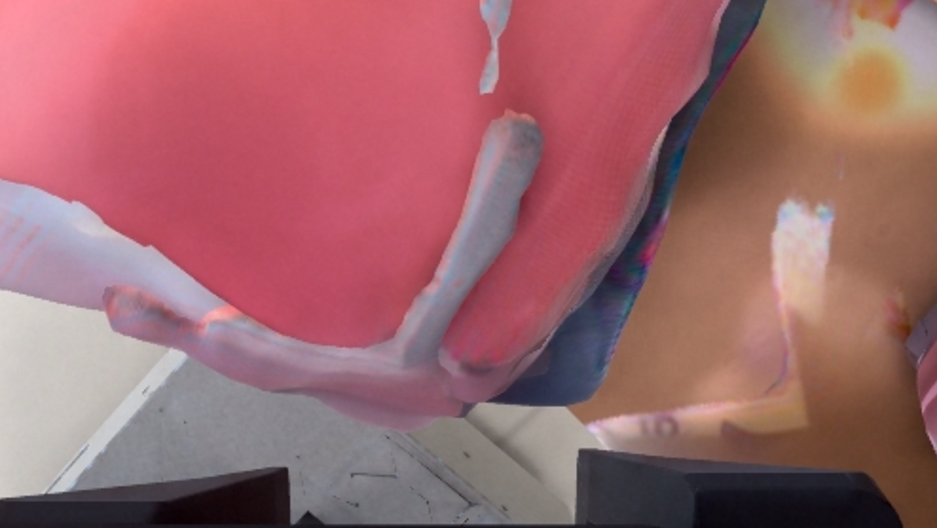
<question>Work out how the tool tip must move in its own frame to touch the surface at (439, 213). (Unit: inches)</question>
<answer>0.0 inches right, 0.9 inches up, 3.6 inches forward.</answer>
